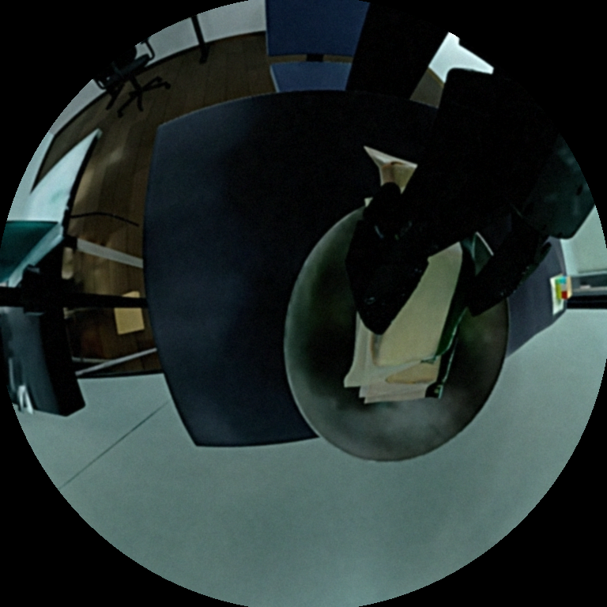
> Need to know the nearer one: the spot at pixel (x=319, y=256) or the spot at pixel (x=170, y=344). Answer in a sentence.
The spot at pixel (x=319, y=256) is nearer the lens.
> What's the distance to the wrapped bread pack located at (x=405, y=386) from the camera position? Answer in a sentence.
I'd say 19.8 cm.
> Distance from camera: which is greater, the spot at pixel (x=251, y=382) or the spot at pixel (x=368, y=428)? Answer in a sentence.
It's the spot at pixel (x=251, y=382).
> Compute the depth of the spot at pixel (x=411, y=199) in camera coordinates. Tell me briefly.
Maybe 6.5 cm.
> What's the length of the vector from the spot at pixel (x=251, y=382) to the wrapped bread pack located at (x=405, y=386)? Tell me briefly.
About 21.6 cm.
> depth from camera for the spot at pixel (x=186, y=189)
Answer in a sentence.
It's roughly 29.7 cm from the lens.
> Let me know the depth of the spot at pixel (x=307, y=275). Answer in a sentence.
I'd say 19.5 cm.
